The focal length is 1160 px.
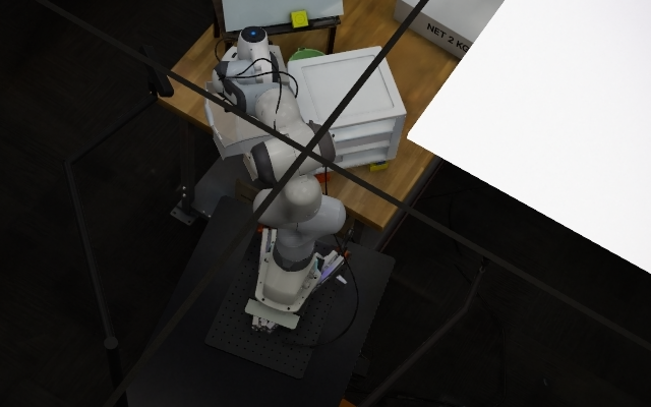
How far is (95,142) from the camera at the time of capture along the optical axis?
3.153 m

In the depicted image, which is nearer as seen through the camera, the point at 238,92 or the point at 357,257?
the point at 238,92

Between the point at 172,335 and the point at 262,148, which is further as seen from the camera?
the point at 172,335

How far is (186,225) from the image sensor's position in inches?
174.60

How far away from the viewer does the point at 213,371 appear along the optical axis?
3370 mm

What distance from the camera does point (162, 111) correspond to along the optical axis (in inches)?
185.01

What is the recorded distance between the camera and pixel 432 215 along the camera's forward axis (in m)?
4.562

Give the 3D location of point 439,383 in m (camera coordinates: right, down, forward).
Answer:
(0.415, 0.651, 4.193)

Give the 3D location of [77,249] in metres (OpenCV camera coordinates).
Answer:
(-0.929, 0.174, 4.337)

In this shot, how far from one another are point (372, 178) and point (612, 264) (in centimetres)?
126.9

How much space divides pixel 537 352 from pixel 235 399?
4.662ft

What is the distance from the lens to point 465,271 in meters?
4.444

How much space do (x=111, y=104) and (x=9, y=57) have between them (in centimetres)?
48.2

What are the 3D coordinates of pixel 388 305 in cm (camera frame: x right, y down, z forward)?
(23.5, 38.3, 433.6)

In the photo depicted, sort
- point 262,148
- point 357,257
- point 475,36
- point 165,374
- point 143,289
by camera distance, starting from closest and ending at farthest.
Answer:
point 262,148 → point 165,374 → point 357,257 → point 475,36 → point 143,289

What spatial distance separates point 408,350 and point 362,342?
822mm

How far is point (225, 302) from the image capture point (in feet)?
11.404

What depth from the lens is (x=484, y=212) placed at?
4592 mm

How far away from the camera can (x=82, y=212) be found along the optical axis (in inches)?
119.73

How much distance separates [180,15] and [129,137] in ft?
2.183

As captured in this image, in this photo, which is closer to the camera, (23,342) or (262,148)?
(262,148)

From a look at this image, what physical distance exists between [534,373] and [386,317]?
0.581 meters

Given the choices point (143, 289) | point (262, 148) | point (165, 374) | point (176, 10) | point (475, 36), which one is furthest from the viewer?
point (176, 10)
